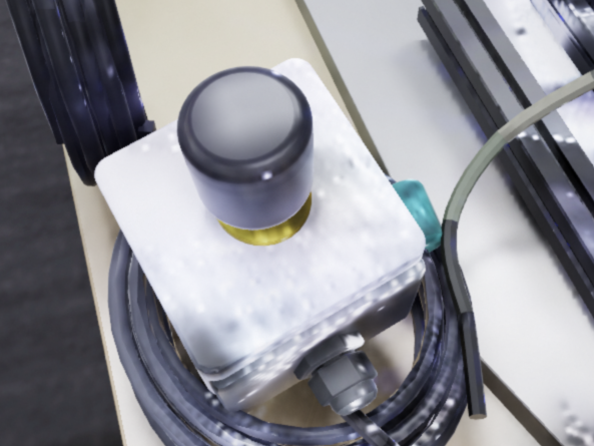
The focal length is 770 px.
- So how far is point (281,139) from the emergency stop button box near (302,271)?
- 5.0cm
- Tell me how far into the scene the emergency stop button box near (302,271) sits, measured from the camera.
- 22.1cm
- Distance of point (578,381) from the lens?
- 28.3cm
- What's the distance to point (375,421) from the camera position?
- 24.7cm
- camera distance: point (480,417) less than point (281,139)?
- nope
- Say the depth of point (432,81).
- 36.3cm
